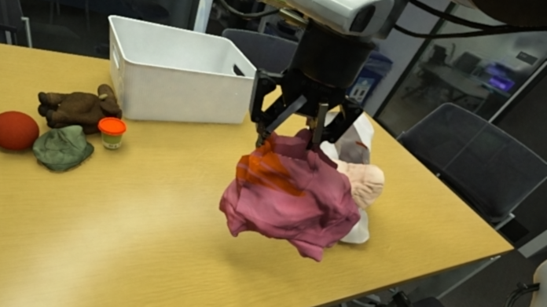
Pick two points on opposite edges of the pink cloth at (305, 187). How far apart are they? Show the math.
Real size ≈ 15.4 cm
Endpoints: (253, 231), (336, 163)
Size in pixels = √((336 − 253)² + (231 − 163)²) = 107 px
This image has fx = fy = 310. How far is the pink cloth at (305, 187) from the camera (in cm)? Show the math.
Distance = focal length × real size / size in pixels = 310 × 15.4 / 107 = 44.6 cm
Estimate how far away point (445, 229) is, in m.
0.904
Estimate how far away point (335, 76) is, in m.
0.319
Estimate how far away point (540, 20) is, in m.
0.192
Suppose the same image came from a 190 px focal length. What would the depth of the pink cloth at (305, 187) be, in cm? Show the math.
Distance = focal length × real size / size in pixels = 190 × 15.4 / 107 = 27.3 cm
